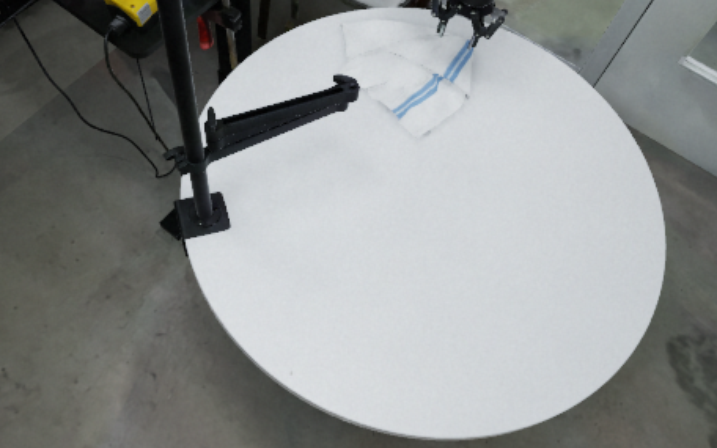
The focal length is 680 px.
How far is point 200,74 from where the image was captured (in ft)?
7.191

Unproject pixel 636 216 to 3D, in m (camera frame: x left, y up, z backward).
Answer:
(-0.519, 0.015, -1.293)

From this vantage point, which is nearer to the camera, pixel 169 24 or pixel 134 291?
pixel 169 24

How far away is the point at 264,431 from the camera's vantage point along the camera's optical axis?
1.715 m

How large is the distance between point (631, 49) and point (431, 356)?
1426 millimetres

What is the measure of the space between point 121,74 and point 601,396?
1.725 meters

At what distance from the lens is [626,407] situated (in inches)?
73.47

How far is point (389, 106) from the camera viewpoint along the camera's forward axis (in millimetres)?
1326

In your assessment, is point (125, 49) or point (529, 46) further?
point (529, 46)

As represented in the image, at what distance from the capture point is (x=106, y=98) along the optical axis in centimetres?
210.5

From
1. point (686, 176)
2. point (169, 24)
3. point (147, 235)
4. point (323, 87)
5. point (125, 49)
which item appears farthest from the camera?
point (686, 176)

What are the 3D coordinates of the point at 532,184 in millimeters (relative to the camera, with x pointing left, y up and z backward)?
(-328, 75, -1297)

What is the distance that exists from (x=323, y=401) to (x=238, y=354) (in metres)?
0.778

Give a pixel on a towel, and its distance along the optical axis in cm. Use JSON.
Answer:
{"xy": [401, 65], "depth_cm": 137.3}

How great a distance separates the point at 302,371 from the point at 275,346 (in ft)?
0.193

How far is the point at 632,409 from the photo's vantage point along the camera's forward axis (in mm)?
1866

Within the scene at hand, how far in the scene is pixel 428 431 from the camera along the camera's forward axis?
1.064 meters

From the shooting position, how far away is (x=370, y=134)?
130.5cm
